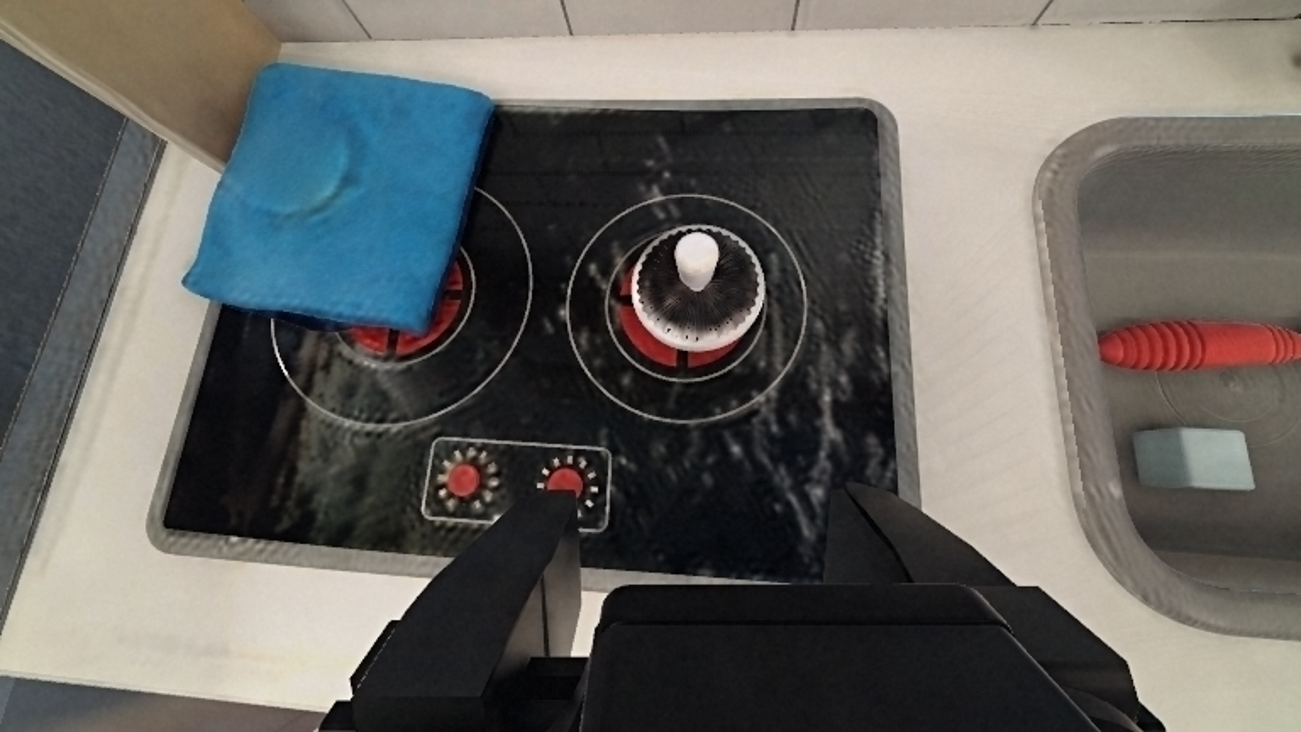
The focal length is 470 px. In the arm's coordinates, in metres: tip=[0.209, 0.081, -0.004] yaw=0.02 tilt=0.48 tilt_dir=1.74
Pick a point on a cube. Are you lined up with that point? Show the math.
Cube: pixel (1227, 456)
Going straight down, the gripper lands at: (694, 508)
Gap right in the picture ~ 0.218 m
Gap up in the picture ~ 0.018 m
Picture right, in the arm's axes = (cos(yaw), sin(yaw)) = (cos(0.02), sin(0.02)) = (1.000, 0.020)
Picture up, in the arm's axes = (-sin(yaw), cos(yaw)) = (-0.020, 1.000)
Move = gap right * picture right + gap up * picture up = 0.218 * (1.000, 0.020) + 0.018 * (-0.020, 1.000) = (0.218, 0.022) m
New position = tip + move = (0.209, 0.081) + (0.218, 0.022) = (0.427, 0.103) m
Length of the move = sqrt(0.218**2 + 0.022**2) = 0.219 m
Lined up (within 0.02 m)? 0.219 >= 0.02, so no
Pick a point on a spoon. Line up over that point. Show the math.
Spoon: pixel (1129, 346)
Going straight down, the gripper lands at: (694, 508)
Gap right in the picture ~ 0.203 m
Gap up in the picture ~ 0.068 m
Picture right, in the arm's axes = (cos(yaw), sin(yaw)) = (cos(0.02), sin(0.02)) = (1.000, 0.020)
Picture up, in the arm's axes = (-sin(yaw), cos(yaw)) = (-0.020, 1.000)
Move = gap right * picture right + gap up * picture up = 0.203 * (1.000, 0.020) + 0.068 * (-0.020, 1.000) = (0.202, 0.072) m
New position = tip + move = (0.209, 0.081) + (0.202, 0.072) = (0.411, 0.153) m
Length of the move = sqrt(0.202**2 + 0.072**2) = 0.214 m
Already lined up (within 0.02 m)? 0.214 >= 0.02, so no
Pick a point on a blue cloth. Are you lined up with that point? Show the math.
Blue cloth: pixel (315, 165)
Going straight down, the gripper lands at: (694, 508)
Gap right in the picture ~ -0.154 m
Gap up in the picture ~ 0.138 m
Picture right, in the arm's axes = (cos(yaw), sin(yaw)) = (cos(0.02), sin(0.02)) = (1.000, 0.020)
Picture up, in the arm's axes = (-sin(yaw), cos(yaw)) = (-0.020, 1.000)
Move = gap right * picture right + gap up * picture up = -0.154 * (1.000, 0.020) + 0.138 * (-0.020, 1.000) = (-0.157, 0.135) m
New position = tip + move = (0.209, 0.081) + (-0.157, 0.135) = (0.052, 0.216) m
Length of the move = sqrt((-0.157)**2 + 0.135**2) = 0.207 m
Lined up (within 0.02 m)? 0.207 >= 0.02, so no
